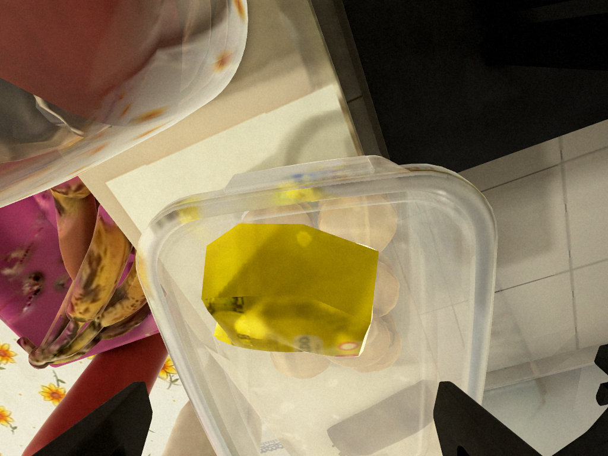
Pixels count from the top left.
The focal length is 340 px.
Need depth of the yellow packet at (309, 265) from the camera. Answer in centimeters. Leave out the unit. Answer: 11
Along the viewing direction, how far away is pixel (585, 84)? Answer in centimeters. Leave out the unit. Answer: 78
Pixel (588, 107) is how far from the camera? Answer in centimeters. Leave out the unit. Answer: 80
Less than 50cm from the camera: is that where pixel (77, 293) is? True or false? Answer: True
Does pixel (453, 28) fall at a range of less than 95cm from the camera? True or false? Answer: True
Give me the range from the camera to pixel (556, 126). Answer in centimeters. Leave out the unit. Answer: 82
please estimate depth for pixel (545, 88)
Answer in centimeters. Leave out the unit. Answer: 79
